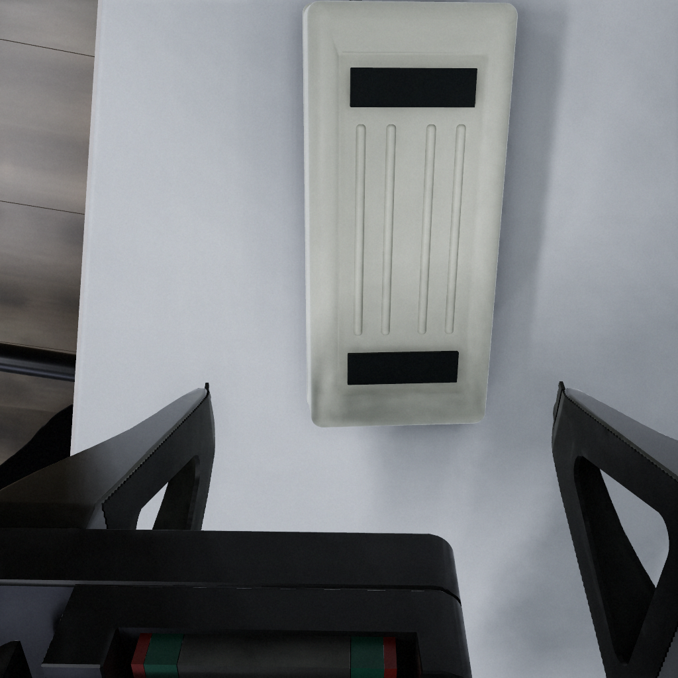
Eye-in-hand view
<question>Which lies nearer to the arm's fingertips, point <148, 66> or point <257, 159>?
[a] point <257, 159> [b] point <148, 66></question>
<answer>[a]</answer>
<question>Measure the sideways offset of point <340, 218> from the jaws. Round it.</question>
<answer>left 0.01 m</answer>
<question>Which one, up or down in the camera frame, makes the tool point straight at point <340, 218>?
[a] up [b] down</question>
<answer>[a]</answer>
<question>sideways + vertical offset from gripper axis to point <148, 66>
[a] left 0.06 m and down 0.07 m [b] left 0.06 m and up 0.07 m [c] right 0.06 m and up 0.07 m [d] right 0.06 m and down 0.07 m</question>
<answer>[b]</answer>
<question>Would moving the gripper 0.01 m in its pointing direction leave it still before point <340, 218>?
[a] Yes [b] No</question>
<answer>[a]</answer>
